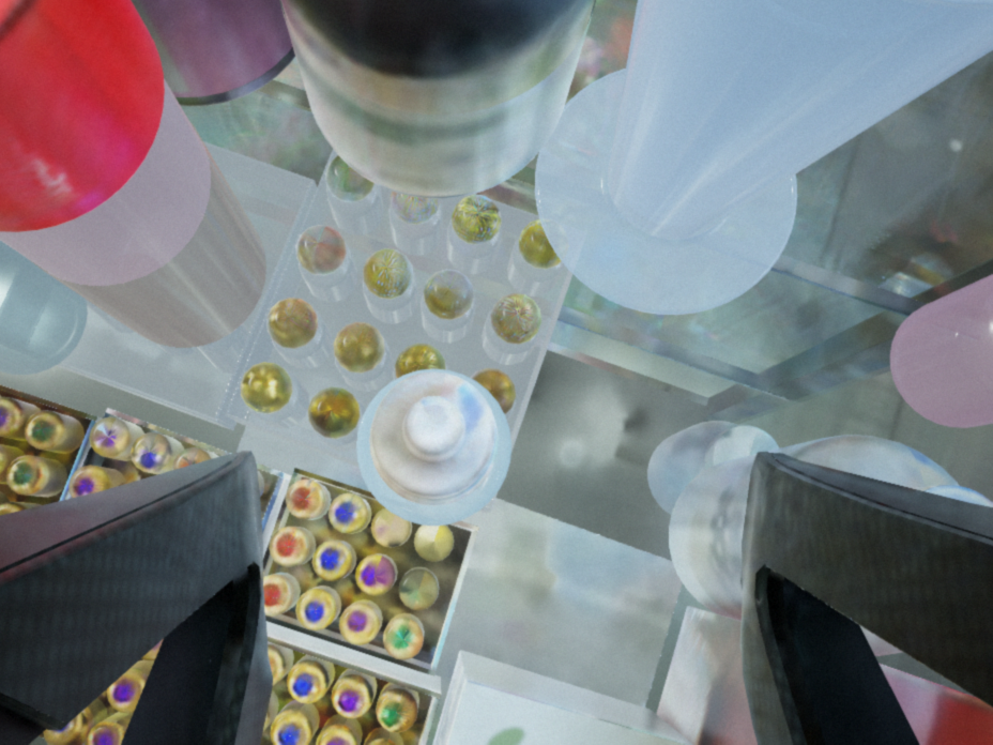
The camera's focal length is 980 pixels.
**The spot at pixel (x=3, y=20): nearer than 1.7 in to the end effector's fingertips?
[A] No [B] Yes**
[A] No

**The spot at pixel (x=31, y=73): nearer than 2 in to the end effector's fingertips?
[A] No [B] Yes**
[A] No

